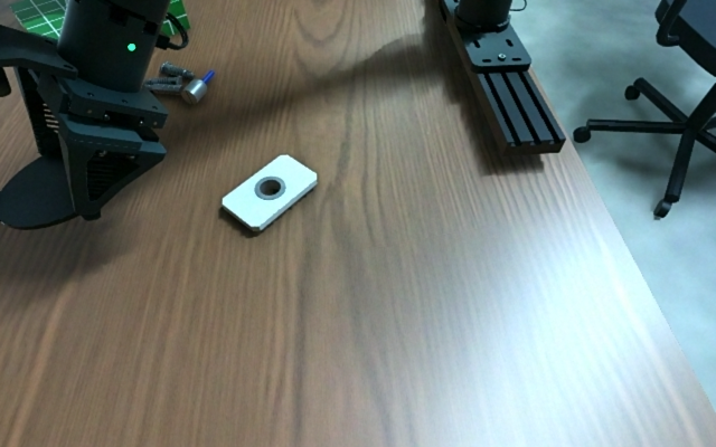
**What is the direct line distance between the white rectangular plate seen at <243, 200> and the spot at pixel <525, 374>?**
28.6 cm.

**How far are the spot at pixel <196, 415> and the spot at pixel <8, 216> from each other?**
21.1 cm.

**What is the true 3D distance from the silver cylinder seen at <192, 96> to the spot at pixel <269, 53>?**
13.4 cm.

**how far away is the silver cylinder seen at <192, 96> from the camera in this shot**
50.9 cm.

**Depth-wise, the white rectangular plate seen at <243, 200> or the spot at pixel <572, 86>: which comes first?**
The white rectangular plate seen at <243, 200>.

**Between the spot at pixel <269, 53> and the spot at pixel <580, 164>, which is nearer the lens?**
The spot at pixel <580, 164>.

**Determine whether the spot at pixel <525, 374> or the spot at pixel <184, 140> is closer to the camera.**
The spot at pixel <525, 374>.

